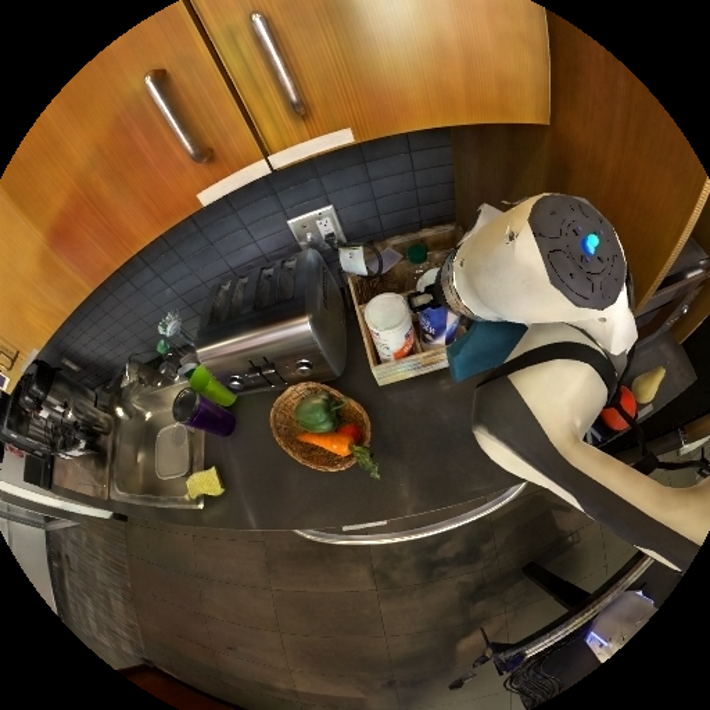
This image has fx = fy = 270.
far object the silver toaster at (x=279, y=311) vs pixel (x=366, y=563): Pixel (x=366, y=563).
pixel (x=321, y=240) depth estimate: 60.9 centimetres.
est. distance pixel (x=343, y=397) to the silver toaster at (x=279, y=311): 20.2 centimetres.
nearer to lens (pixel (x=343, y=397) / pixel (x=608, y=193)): Pixel (x=608, y=193).
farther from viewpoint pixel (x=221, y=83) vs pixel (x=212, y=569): Pixel (x=212, y=569).
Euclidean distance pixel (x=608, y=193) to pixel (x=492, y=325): 19.7 centimetres.
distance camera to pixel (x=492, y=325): 27.5 centimetres.
